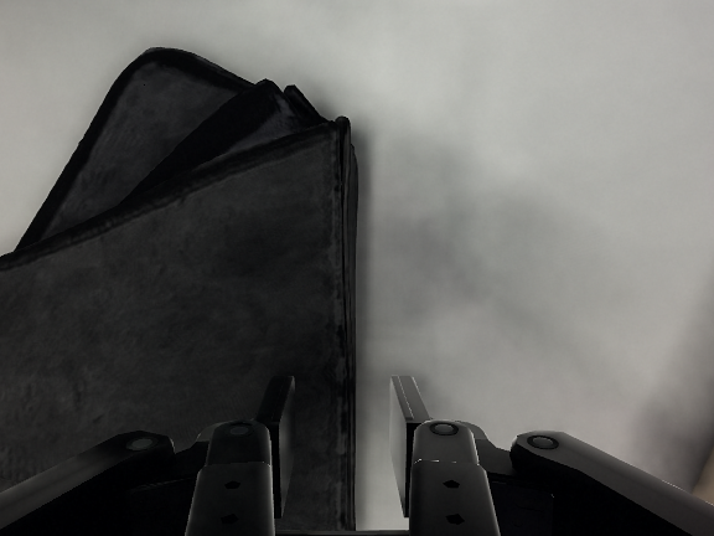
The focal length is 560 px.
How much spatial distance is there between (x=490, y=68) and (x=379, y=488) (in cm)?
17.1

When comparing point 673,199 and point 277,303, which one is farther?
point 673,199

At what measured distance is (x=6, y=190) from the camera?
8.92 inches

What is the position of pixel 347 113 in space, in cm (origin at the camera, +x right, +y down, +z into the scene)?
(-0.4, -6.3, 23.2)

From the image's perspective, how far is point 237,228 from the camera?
188mm

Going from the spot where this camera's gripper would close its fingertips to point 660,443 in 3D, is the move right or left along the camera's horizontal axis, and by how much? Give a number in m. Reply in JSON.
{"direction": "right", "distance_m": 0.112}

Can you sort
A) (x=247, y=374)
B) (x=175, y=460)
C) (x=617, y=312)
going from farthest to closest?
(x=617, y=312)
(x=247, y=374)
(x=175, y=460)

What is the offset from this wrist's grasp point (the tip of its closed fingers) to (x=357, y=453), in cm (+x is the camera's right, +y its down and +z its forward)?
(0.5, 2.7, 4.3)

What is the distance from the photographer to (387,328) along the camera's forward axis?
0.213m

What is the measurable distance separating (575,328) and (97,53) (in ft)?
0.741

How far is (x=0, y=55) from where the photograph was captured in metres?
0.240

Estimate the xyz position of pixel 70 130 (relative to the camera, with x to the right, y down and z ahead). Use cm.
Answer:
(-12.0, -5.7, 23.2)

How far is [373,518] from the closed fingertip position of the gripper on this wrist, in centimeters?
6.3

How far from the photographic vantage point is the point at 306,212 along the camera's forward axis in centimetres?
19.2

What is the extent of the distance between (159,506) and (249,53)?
7.51 inches

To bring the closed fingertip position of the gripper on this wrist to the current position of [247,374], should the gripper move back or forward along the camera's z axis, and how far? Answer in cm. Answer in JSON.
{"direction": "forward", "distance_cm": 2.3}

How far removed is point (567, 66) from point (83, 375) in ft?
0.712

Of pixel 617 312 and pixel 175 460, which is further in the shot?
pixel 617 312

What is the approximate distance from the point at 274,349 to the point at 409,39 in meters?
0.143

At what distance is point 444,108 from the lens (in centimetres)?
23.2

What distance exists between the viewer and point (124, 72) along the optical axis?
228 millimetres

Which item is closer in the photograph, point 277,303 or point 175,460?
point 175,460

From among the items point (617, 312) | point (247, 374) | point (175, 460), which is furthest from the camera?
point (617, 312)

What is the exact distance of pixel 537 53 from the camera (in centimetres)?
23.6

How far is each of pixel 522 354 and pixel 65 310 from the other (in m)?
0.161

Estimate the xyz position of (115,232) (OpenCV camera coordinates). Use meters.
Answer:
(-0.083, -0.012, 0.192)

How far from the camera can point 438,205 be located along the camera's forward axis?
223 millimetres
